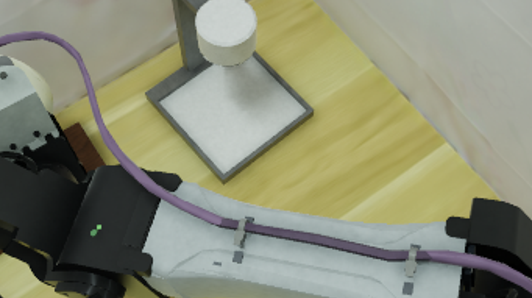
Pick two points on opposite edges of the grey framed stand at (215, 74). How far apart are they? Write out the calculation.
Actual size: about 19.5 cm
Opposite edges: (174, 21), (272, 147)
Apparent size = sqrt((272 - 174)^2 + (147 - 21)^2) = 160 px
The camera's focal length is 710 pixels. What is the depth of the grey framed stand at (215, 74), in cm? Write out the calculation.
Distance = focal length * actual size / apparent size = 710 * 19.5 / 160 = 86.5 cm
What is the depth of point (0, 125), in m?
0.540
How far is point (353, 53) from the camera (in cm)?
96.6
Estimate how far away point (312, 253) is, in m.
0.391
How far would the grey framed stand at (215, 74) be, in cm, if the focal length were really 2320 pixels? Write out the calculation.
Distance = focal length * actual size / apparent size = 2320 * 19.5 / 160 = 282.8 cm
